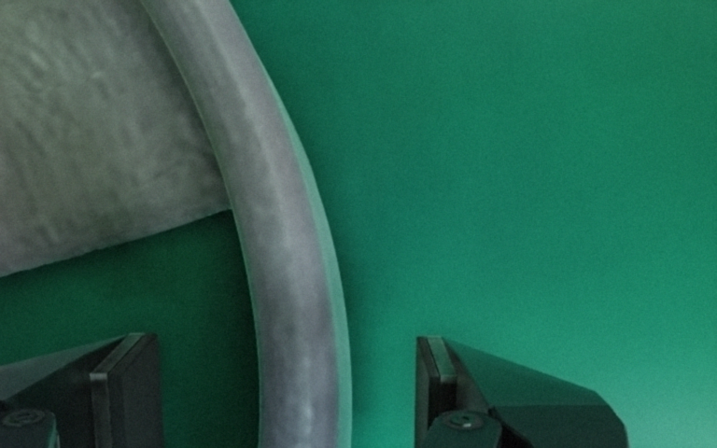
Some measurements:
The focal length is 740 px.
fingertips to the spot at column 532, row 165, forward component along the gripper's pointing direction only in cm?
Ignoring sideways offset, the spot at column 532, row 165 is ahead of the fingertips along the gripper's pointing direction by 3.4 centimetres.

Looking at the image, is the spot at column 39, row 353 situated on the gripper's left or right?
With the gripper as reference, the spot at column 39, row 353 sits to the left.

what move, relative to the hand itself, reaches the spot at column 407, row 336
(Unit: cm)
Along the gripper's own axes, the spot at column 407, row 336 is offset from the fingertips by 2.2 centimetres to the right, 0.4 centimetres up and 2.6 centimetres forward.

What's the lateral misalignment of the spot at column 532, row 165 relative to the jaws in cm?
The horizontal offset in the image from the tool tip to the spot at column 532, row 165 is 5.0 centimetres to the right.

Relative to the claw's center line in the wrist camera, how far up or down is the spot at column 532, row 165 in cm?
In the gripper's frame, the spot at column 532, row 165 sits relative to its pointing line, up or down, at 4.0 centimetres up.

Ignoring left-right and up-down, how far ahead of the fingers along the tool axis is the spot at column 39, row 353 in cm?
The along-axis distance from the fingertips to the spot at column 39, row 353 works out to 2.5 centimetres.

